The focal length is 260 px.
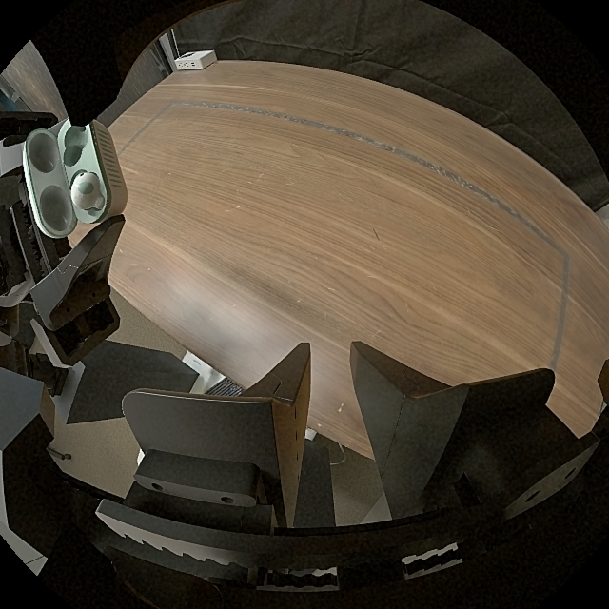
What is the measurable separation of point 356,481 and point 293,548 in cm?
130.5

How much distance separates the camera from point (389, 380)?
0.07 m

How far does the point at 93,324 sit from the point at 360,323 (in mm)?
294

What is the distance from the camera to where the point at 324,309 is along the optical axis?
34.3 centimetres

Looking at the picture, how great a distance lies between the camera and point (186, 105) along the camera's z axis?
1.648ft

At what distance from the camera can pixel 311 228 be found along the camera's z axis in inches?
14.75

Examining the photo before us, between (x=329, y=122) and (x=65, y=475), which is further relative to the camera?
(x=329, y=122)

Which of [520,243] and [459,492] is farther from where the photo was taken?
[520,243]

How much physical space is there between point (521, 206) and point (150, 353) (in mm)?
1008

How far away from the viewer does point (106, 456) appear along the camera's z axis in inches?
43.13

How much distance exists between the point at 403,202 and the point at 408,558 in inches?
39.29

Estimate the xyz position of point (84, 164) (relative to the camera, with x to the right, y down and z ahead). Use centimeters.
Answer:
(-10.0, -6.4, 7.7)

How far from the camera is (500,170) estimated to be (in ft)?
1.29

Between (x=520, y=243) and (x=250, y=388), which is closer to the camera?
(x=250, y=388)

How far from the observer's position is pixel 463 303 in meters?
0.33

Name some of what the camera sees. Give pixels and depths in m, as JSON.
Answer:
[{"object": "earbud", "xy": [88, 196], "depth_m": 0.077}, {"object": "white power strip box", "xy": [186, 61], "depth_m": 0.539}]

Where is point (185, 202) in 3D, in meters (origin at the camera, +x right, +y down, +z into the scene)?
(-0.210, -0.180, 0.407)

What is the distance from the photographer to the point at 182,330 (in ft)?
1.14
